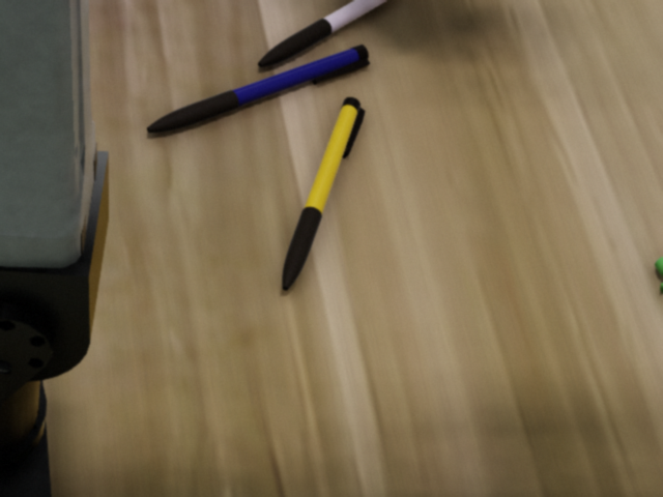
* **the spot at pixel 148,133 ↔ the yellow pen near 349,109 distance (inches):** 4.4
* **the blue pen near 309,70 depth (from camera) (inches):** 37.3
* **the spot at pixel 509,19 camera distance (inches):** 40.4
* **lens-to-white pen near 303,38 distance (inches):** 38.0
